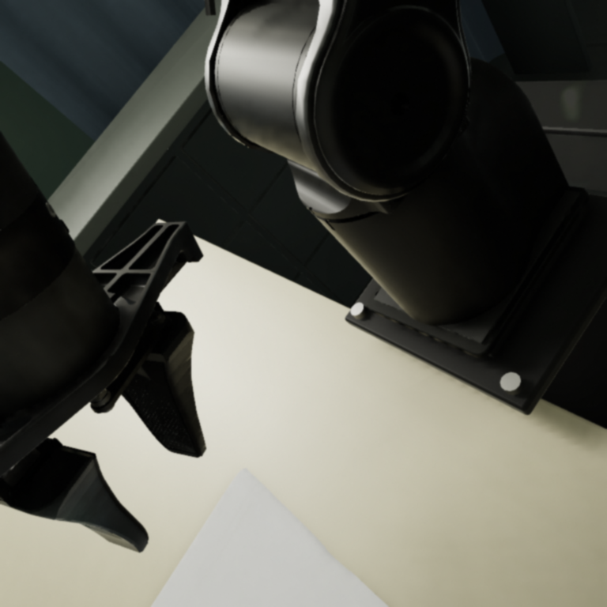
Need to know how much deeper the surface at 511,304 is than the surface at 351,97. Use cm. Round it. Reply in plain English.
From the camera, the surface at 511,304 is more distant than the surface at 351,97 by 9 centimeters.
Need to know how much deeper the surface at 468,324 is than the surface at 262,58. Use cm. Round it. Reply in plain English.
From the camera, the surface at 468,324 is more distant than the surface at 262,58 by 7 centimeters.
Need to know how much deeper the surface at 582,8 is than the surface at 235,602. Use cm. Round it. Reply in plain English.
From the camera, the surface at 582,8 is more distant than the surface at 235,602 by 126 centimeters.
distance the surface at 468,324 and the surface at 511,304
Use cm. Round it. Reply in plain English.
The distance separating the surface at 468,324 and the surface at 511,304 is roughly 2 centimeters.
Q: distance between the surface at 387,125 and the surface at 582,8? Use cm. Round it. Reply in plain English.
Measured in 3D, the distance from the surface at 387,125 to the surface at 582,8 is 175 centimeters.
